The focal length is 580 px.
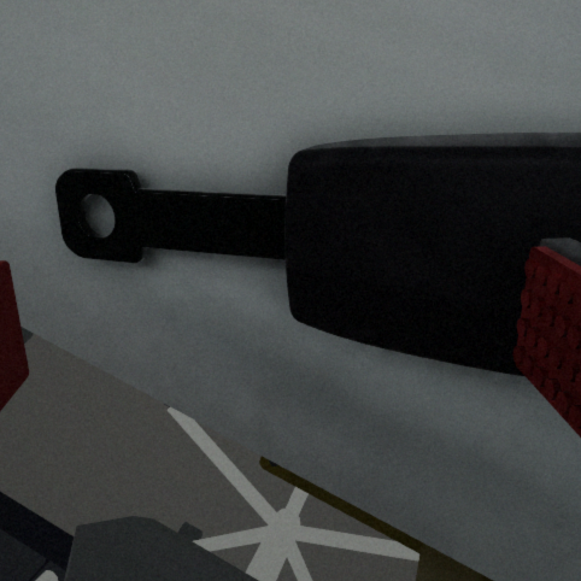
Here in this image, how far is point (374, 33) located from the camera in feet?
0.48

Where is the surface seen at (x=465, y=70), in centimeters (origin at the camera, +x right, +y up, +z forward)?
(4.1, 5.2, 14.1)

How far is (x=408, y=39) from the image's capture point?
0.14 metres

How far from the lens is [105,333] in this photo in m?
0.20

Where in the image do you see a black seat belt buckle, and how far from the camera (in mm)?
(421, 245), 127 mm

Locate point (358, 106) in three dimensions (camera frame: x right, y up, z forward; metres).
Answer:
(0.017, 0.047, 0.152)

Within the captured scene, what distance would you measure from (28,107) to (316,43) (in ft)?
0.32

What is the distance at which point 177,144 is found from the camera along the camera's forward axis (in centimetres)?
17.1

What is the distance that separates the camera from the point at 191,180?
17.3 cm

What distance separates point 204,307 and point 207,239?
0.092 feet

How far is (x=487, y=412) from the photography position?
167mm

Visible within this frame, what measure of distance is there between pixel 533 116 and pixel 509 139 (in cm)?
2.2

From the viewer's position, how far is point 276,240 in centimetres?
16.0

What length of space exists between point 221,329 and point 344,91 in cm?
8.2

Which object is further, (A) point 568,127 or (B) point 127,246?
(B) point 127,246

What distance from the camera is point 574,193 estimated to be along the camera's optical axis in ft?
0.37

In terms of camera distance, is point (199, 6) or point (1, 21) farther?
point (1, 21)

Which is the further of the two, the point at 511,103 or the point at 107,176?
the point at 107,176
